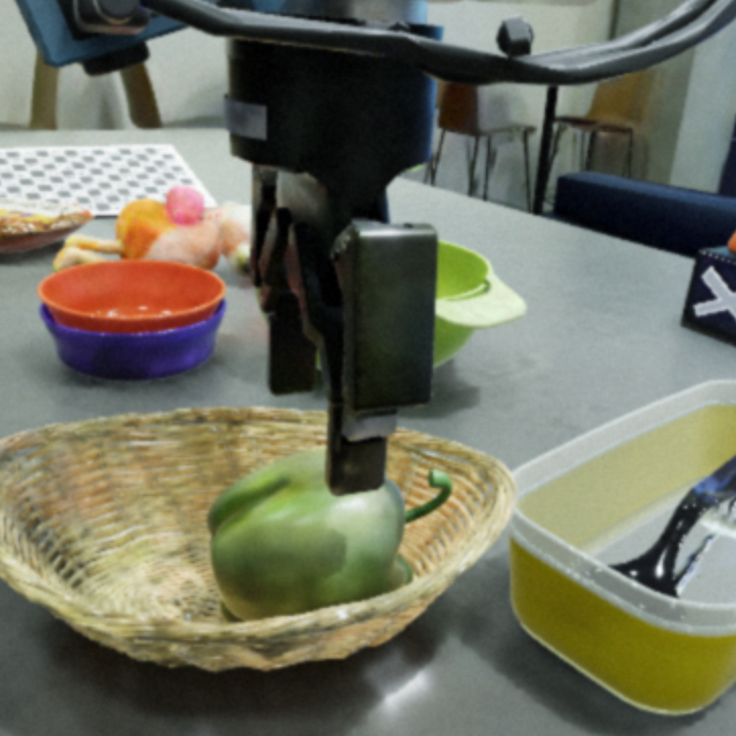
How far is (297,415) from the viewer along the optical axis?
0.42m

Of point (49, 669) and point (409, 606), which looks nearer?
point (409, 606)

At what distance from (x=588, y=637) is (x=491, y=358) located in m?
0.38

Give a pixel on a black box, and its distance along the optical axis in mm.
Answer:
(730, 287), 736 mm

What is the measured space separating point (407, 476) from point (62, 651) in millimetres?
174

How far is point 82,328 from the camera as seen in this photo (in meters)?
0.57

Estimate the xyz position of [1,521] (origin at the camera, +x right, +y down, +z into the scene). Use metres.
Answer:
(-0.151, 0.063, 0.332)

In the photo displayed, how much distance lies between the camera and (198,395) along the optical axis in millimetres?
587

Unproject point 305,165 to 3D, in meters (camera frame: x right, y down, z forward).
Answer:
(-0.020, -0.065, 0.259)

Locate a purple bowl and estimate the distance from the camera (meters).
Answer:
(106,362), 0.582 meters

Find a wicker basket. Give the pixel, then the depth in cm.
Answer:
[151, 627], 27.0 cm

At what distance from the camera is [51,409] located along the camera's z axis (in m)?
0.55

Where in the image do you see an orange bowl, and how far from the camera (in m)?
(179, 291), 0.682 m

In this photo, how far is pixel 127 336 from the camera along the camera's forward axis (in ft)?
1.86

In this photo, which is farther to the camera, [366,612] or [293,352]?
[293,352]

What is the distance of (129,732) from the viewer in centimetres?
30.5

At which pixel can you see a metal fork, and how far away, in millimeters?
(734,527), 446 millimeters

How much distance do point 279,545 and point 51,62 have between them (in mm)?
194

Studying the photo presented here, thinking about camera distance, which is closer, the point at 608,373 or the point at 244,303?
the point at 608,373

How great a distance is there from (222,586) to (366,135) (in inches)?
7.27

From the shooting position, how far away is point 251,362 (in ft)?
2.13

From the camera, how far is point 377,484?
29.6cm
